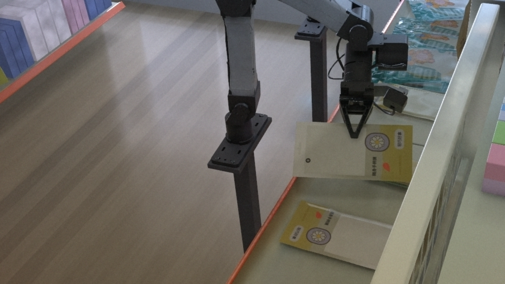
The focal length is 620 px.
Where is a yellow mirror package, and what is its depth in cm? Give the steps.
Position in the image: (320, 143)
Edge pixels: (294, 148), (412, 153)
Span in the image = √((412 - 294)² + (153 - 148)²) = 118 px
Actual span ≈ 22.9 cm
Depth = focal length · actual span / span in the image = 620 · 22.9 / 118 = 120.3 cm
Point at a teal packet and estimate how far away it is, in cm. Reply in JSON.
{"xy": [390, 82], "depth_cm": 161.6}
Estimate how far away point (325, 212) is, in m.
1.26
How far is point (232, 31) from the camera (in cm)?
128.3
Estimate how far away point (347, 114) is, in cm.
123.9
